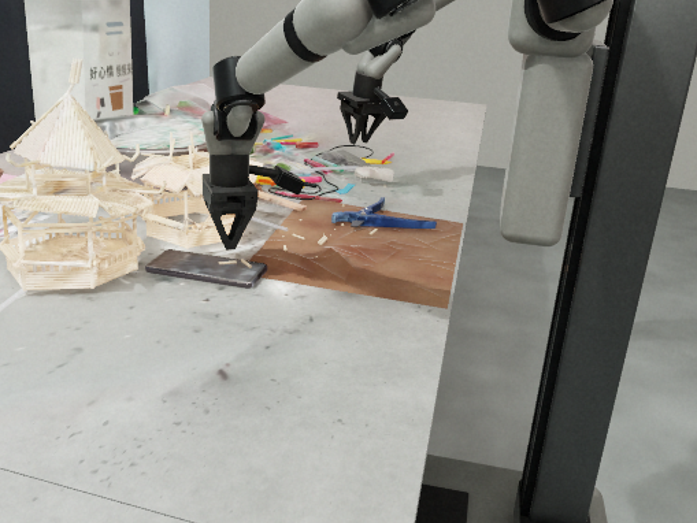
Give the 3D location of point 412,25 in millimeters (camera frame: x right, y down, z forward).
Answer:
(68, -249, 766)

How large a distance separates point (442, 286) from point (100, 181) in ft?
1.756

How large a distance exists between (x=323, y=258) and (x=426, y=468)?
2.110 ft

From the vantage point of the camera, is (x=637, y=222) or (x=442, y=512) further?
(x=442, y=512)

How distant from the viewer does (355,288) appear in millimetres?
1078

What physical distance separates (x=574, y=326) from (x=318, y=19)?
66.8cm

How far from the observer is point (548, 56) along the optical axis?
100.4 centimetres

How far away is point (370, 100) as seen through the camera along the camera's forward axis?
1.441m

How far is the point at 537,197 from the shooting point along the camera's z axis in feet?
3.517

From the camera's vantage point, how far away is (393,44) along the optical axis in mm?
1418

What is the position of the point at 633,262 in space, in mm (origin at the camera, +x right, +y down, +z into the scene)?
(436, 1, 1111)

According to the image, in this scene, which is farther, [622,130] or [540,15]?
[622,130]

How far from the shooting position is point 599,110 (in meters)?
1.052

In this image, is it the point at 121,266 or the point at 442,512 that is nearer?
the point at 121,266

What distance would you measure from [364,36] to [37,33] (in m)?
1.125

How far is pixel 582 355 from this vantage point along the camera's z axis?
3.877ft

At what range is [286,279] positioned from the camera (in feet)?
3.574

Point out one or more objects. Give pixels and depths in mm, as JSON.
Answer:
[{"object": "brown paper sheet", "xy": [418, 277], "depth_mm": 1134}, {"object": "tall stick pavilion", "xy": [91, 253], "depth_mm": 988}, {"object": "black phone", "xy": [188, 266], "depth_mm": 1087}]
